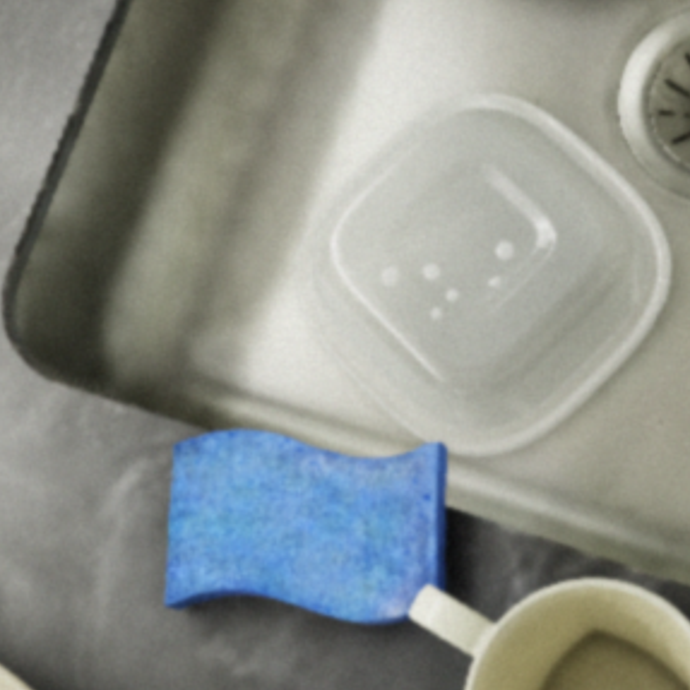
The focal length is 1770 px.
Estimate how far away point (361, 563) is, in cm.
73.0
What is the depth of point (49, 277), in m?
0.853
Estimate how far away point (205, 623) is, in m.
0.753
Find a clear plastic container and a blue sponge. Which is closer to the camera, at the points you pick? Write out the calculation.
Clear plastic container: pixel (443, 296), depth ≈ 87.2 cm
Blue sponge: pixel (260, 498), depth ≈ 74.1 cm
Compare the depths: 74.1 < 87.2
Closer to the camera: blue sponge
